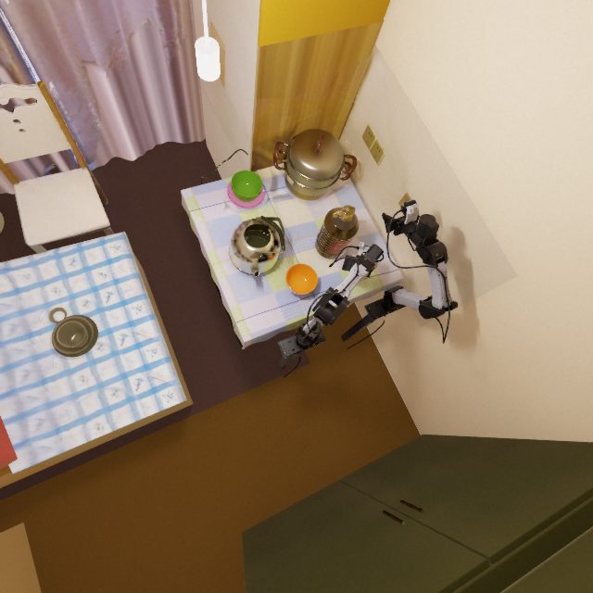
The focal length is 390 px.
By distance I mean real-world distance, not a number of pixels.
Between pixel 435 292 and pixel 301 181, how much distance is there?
821mm

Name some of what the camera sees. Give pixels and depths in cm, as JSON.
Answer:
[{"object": "steel steamer tier", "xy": [309, 182], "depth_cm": 184.2}, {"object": "round metal kitchenware", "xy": [69, 334], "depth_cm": 185.7}, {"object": "orange bowl", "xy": [302, 278], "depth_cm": 188.2}, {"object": "large oil bottle", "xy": [330, 244], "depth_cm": 179.2}, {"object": "steel steamer lid", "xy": [309, 154], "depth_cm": 177.4}, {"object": "white chair", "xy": [82, 212], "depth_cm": 213.2}]

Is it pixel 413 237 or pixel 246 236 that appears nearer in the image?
pixel 413 237

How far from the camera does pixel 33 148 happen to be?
2001 millimetres

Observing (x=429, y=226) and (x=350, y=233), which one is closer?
(x=429, y=226)

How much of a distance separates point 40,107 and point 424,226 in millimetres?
1834

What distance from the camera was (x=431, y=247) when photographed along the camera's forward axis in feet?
4.566

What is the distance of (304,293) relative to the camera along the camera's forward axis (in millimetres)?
1782

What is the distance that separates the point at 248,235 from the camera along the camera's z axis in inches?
75.20

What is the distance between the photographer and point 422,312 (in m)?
1.555

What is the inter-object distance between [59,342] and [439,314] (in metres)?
1.633

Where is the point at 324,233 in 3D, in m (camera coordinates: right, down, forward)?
(0.127, -0.281, 1.767)

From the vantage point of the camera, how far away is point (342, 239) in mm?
1721

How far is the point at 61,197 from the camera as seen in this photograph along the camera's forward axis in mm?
2140

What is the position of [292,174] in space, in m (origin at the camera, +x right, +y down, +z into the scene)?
(-0.020, -0.578, 1.865)

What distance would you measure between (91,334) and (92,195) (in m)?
0.806

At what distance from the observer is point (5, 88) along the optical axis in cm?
171.4

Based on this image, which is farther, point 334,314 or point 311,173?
point 311,173
